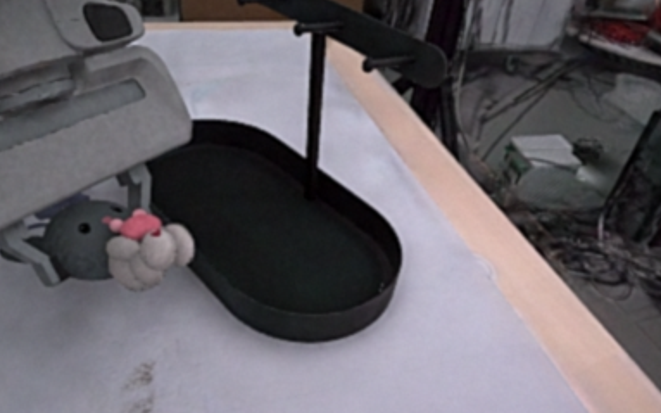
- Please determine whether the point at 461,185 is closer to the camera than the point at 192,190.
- No
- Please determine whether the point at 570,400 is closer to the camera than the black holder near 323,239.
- Yes
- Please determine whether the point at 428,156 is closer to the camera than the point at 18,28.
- No
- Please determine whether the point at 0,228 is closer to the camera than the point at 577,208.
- Yes
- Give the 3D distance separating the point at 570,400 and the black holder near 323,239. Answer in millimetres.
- About 226 mm.
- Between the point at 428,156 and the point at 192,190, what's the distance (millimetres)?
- About 296 mm apart.
